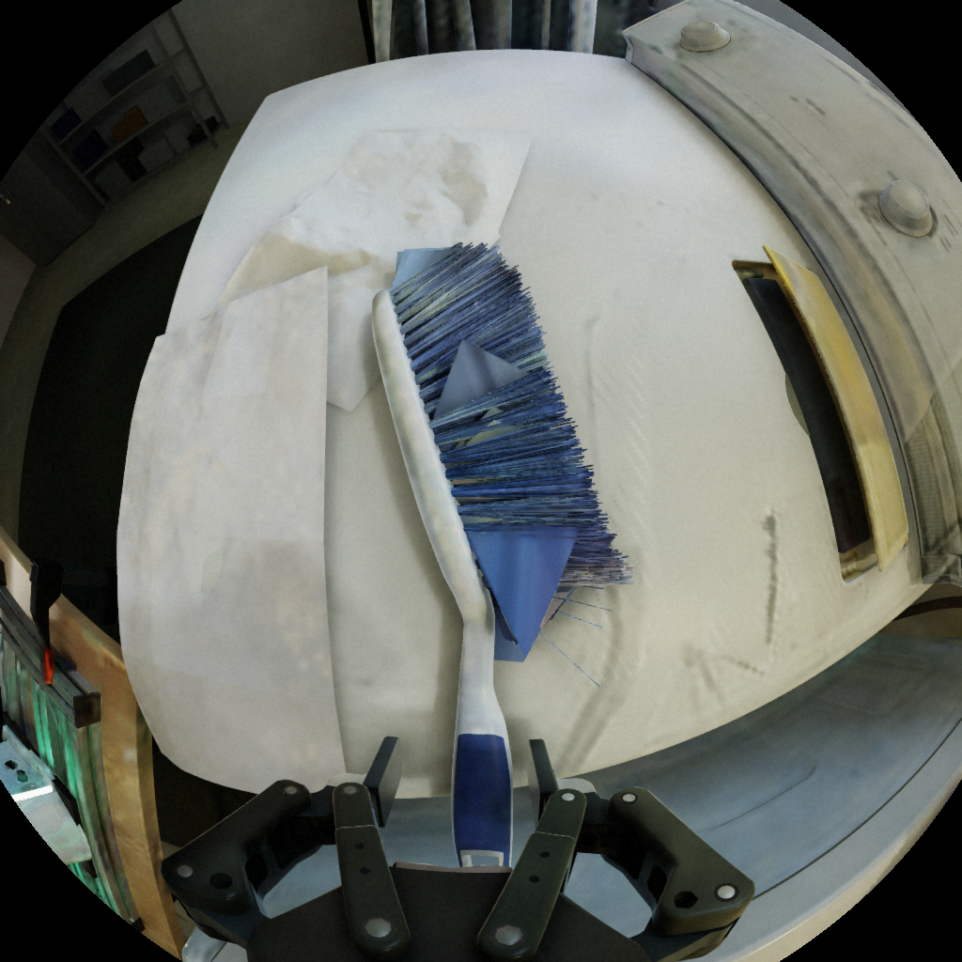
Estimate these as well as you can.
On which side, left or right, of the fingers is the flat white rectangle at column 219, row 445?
Left.
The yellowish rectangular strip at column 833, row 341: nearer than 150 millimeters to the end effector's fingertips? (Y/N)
N.
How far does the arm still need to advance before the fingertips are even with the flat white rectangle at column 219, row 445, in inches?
0.8 inches.
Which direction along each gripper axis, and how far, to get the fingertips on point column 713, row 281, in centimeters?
Right: 16.0 centimeters, up: 25.1 centimeters, forward: 4.1 centimeters.
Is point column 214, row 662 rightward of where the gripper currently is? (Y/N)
N.
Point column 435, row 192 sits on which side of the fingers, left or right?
Left.
